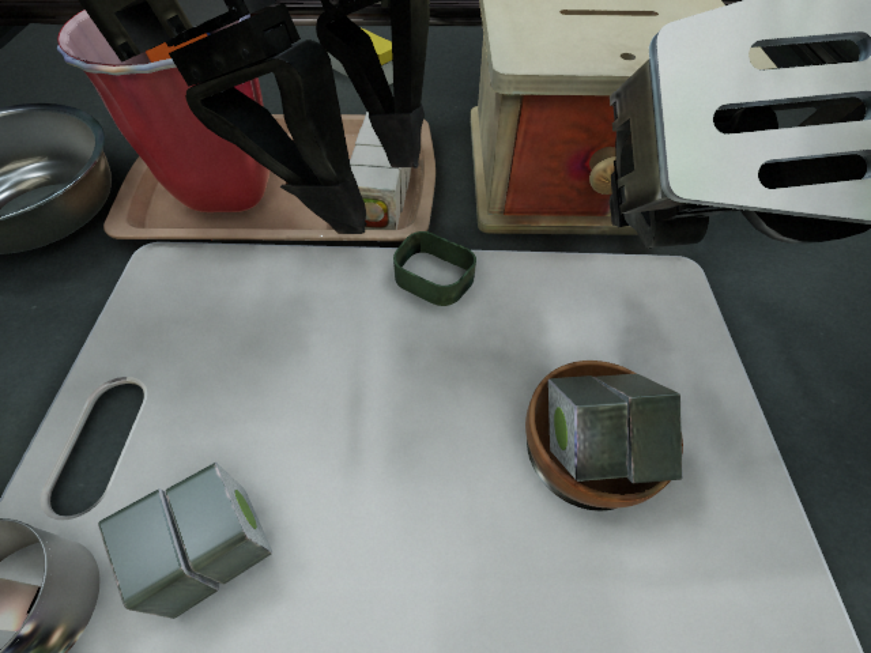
Before I do anything, I need to know how wide the dark green band is.
(A) 0.026 m (B) 0.051 m
Answer: B
So how far away from us is the dark green band in this picture?
(A) 0.301 m (B) 0.165 m
Answer: A
Please determine how far apart the silver metal bowl @ <46, 139> and the dark green band @ <455, 256> are.
(A) 0.198 m (B) 0.318 m
Answer: B
The grey-green block @ <574, 426> or the silver metal bowl @ <46, 139>: which one is nearer the camera?
(A) the grey-green block (B) the silver metal bowl
Answer: A
